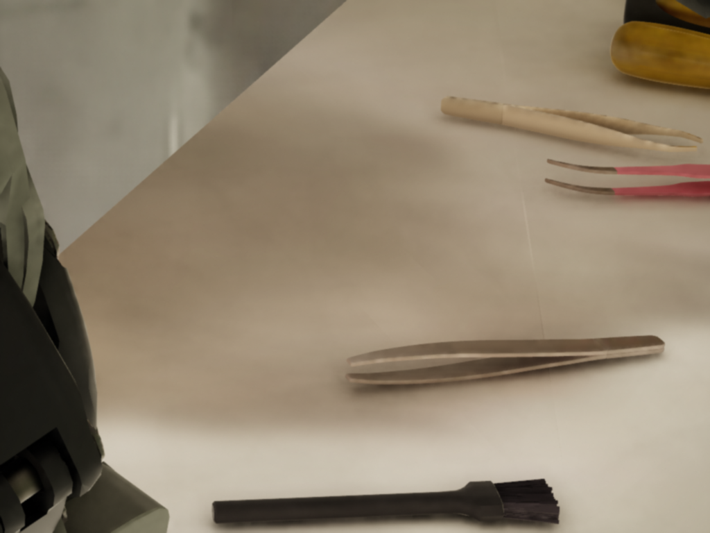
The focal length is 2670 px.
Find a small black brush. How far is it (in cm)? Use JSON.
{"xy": [537, 505], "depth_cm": 59.6}
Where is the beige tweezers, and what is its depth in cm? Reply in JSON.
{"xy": [549, 119], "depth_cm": 84.4}
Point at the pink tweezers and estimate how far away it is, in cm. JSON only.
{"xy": [667, 189], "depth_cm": 79.9}
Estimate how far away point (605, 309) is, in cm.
71.6
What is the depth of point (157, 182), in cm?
79.2
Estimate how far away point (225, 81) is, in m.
1.235
